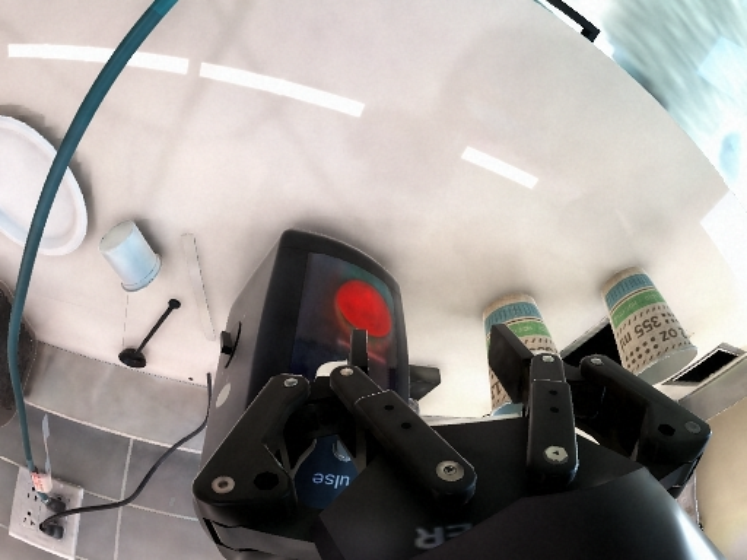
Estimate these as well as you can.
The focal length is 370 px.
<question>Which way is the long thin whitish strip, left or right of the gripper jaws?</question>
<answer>Left.</answer>
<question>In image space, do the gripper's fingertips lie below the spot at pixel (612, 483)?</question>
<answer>No.</answer>
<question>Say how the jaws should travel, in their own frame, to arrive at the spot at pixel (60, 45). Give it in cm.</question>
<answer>Left 22.7 centimetres, then up 18.1 centimetres, then forward 2.6 centimetres.</answer>
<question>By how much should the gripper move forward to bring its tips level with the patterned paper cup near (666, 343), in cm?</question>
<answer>7.3 centimetres.</answer>
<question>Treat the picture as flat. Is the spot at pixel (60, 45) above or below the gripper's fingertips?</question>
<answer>Above.</answer>
